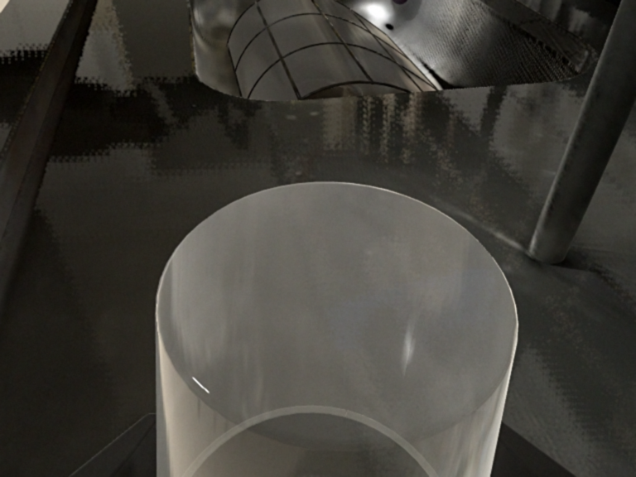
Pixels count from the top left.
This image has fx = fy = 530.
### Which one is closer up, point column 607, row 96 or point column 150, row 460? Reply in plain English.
Of point column 607, row 96 and point column 150, row 460, the shallower in depth is point column 150, row 460.

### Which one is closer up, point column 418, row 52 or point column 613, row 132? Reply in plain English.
Of point column 418, row 52 and point column 613, row 132, the shallower in depth is point column 613, row 132.

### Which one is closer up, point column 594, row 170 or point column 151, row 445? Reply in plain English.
Of point column 594, row 170 and point column 151, row 445, the shallower in depth is point column 151, row 445.

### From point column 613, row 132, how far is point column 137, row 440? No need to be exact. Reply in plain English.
A string stretched from point column 613, row 132 to point column 137, row 440 would measure 0.18 m.

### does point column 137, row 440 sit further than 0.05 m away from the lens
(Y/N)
Y

